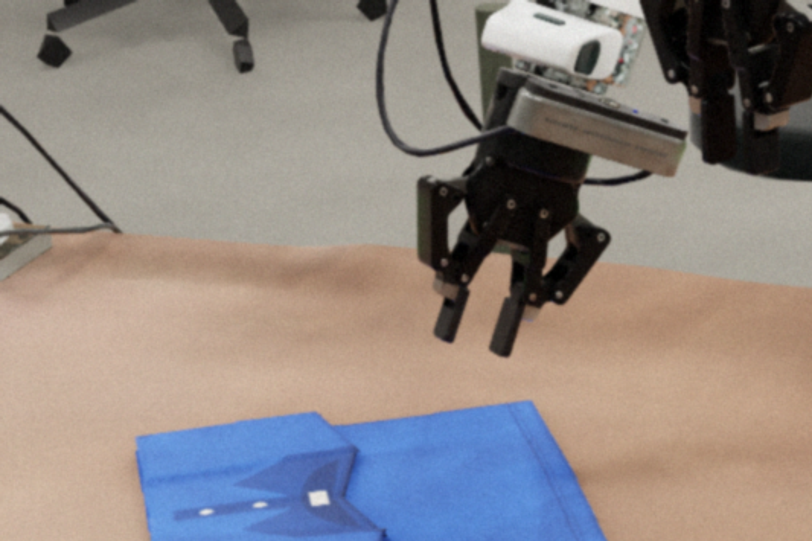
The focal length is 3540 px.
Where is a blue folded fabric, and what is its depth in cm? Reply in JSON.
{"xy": [273, 529], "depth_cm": 232.2}
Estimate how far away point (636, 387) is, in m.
2.544
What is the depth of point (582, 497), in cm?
235.0
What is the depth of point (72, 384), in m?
2.631
